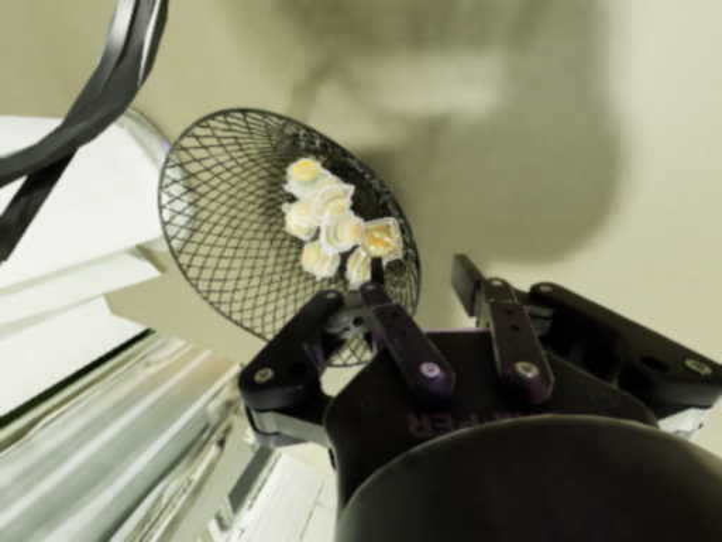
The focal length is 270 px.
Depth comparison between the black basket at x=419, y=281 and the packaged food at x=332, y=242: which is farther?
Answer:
Of the black basket at x=419, y=281 and the packaged food at x=332, y=242, the more distant from the viewpoint is the packaged food.
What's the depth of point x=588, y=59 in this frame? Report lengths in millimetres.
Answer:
Looking through the camera, point x=588, y=59 is about 169mm away.
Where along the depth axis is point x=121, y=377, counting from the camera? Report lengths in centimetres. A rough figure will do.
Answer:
The distance between the lens and point x=121, y=377 is 52cm.
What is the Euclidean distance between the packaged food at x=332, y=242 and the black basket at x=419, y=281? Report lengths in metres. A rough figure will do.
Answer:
The 3D distance between the packaged food at x=332, y=242 and the black basket at x=419, y=281 comes to 0.11m.
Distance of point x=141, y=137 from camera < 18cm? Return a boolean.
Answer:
false
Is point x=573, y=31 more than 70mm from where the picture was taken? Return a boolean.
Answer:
true
